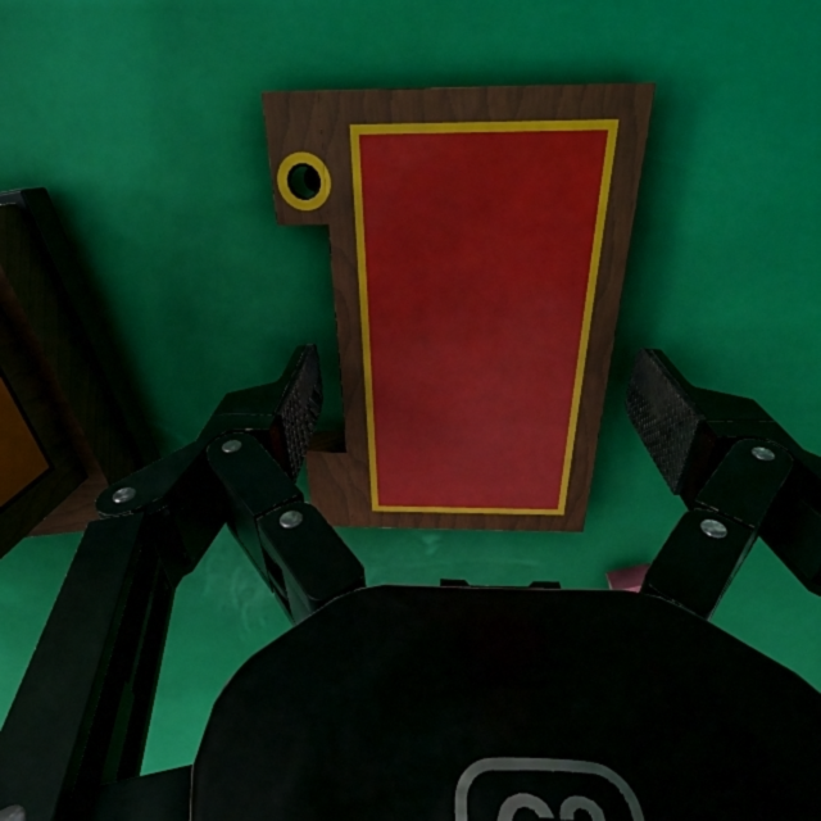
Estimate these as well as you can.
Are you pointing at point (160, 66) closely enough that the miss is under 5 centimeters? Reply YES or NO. NO
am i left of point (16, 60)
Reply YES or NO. NO
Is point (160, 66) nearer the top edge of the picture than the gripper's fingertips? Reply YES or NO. YES
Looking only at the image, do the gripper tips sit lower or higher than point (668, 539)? higher
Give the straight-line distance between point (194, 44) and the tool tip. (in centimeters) roughly 10.7 centimeters
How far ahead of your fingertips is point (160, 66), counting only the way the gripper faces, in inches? roughly 0.3 inches
